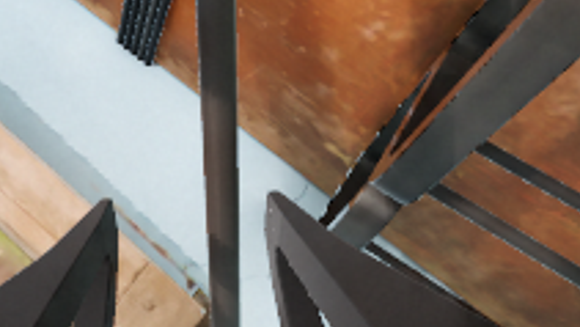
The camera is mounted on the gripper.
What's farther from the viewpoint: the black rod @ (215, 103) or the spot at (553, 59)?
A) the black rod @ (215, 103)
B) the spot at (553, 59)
B) the spot at (553, 59)
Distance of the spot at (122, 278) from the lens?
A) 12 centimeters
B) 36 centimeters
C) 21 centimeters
B) 36 centimeters
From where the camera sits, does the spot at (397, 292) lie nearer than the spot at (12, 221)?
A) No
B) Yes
B) Yes
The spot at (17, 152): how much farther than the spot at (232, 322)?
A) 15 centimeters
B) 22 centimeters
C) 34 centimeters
B) 22 centimeters
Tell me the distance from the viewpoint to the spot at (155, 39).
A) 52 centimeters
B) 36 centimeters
A) 52 centimeters
